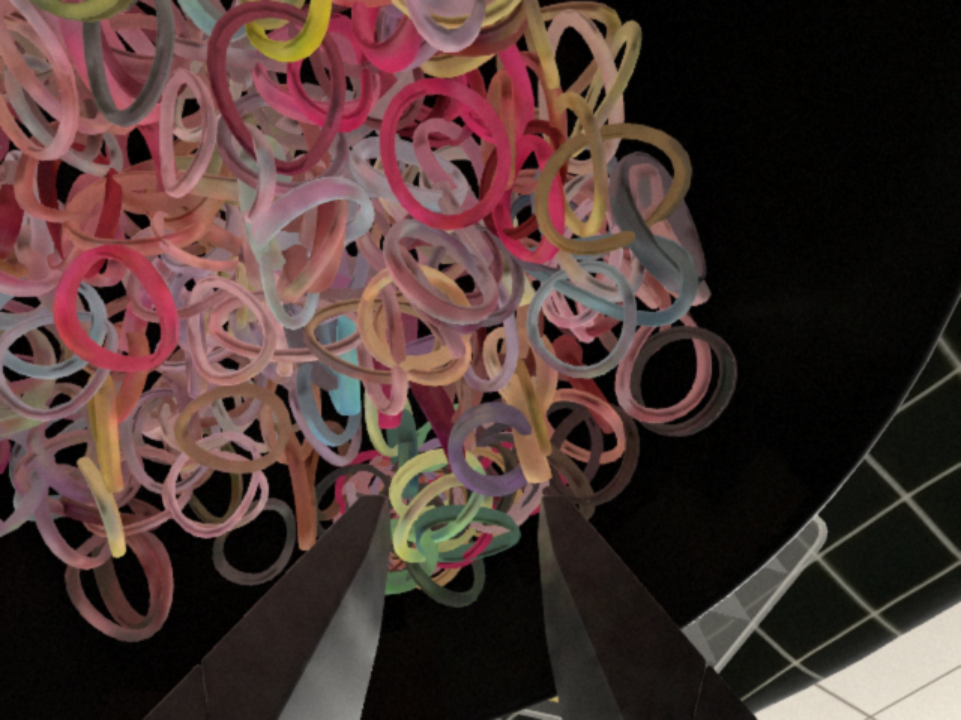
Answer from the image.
the purple rubber band at pixel (500, 408) z distance from camera (cm): 10
gripper advance to level with pixel (86, 287) (cm): 3
Wrist-cam up/down from the tool axis toward the olive-yellow hair tie at pixel (569, 146): up
required lateral move for the bright pink hair tie at pixel (386, 143): left
gripper lateral delta to pixel (86, 287) (cm; count right as positive): -7
